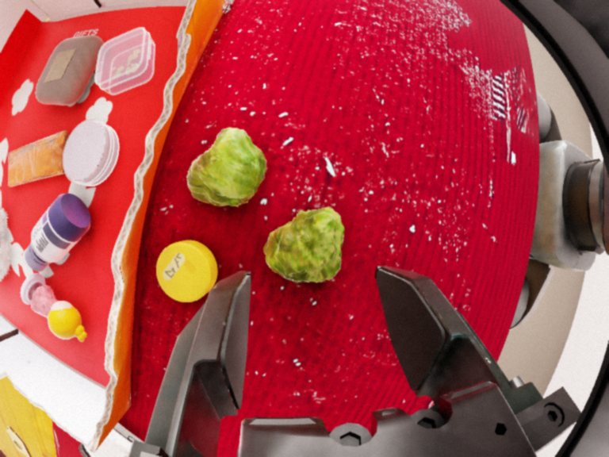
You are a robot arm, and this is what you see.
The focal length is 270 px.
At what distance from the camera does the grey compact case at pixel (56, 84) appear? 98 millimeters, roughly.
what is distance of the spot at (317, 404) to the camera 140 millimeters, roughly.
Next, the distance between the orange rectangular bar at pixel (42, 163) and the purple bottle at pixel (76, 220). Somewhere around 66 millimeters.
